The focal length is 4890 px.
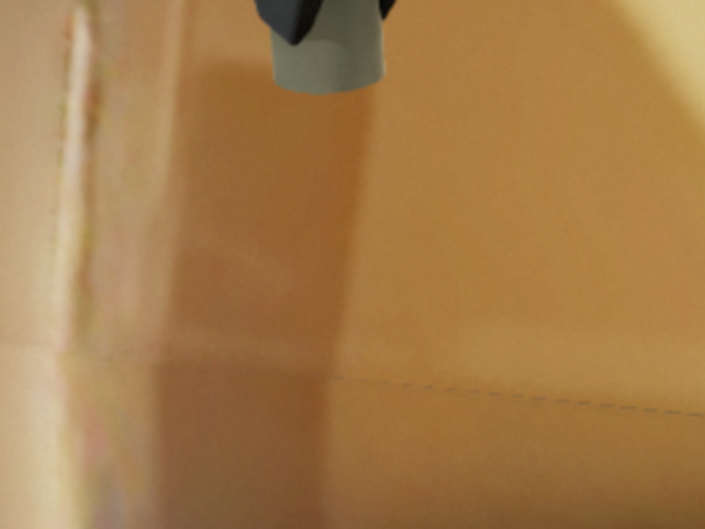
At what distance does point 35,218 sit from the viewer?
4.137ft

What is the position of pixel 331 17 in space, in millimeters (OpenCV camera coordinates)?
(-4, -52, 1031)

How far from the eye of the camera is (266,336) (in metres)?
1.246

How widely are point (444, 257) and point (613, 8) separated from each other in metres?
0.076

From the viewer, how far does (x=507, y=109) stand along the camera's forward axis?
1227 mm

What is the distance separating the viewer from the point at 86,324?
4.129 feet

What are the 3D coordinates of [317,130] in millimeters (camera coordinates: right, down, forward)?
(-9, -34, 1240)

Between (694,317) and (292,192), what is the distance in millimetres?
108

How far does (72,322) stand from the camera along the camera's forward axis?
126.0 centimetres

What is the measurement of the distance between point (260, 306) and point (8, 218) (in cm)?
7.1

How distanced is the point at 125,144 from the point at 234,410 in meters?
0.073

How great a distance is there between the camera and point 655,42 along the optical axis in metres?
1.216

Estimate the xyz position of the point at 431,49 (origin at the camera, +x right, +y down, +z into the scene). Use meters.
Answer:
(0.020, -0.054, 1.232)

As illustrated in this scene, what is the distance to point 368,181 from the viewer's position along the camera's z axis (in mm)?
1237

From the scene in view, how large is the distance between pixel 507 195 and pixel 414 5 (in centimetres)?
5.3

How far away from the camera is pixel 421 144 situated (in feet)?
4.046

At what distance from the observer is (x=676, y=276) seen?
121.7cm

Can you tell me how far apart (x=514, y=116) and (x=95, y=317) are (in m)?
0.122
